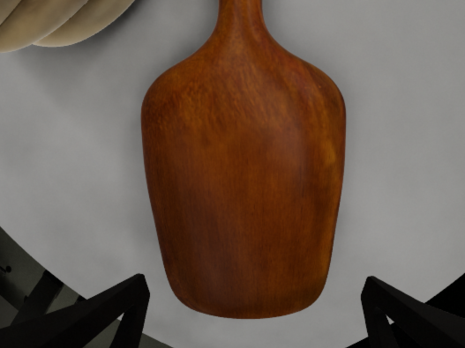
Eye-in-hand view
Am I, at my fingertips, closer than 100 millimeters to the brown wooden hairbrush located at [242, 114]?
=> Yes.
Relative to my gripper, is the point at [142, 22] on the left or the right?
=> Left!
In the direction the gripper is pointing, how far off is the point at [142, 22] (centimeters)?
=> I'd say 4.0 centimeters.
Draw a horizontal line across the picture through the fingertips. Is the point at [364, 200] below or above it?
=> In the picture, the point at [364, 200] is above the fingertips.
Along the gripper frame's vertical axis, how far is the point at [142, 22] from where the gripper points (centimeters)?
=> Shift 11.9 centimeters up.
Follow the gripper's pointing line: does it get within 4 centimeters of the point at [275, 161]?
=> No.
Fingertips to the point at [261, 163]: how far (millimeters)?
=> The point at [261, 163] is 56 millimeters away.
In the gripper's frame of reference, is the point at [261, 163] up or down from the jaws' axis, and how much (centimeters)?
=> Move 5.6 centimeters up.
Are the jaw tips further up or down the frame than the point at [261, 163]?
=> The jaw tips are further down in the frame.
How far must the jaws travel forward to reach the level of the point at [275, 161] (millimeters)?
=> About 6 millimeters.
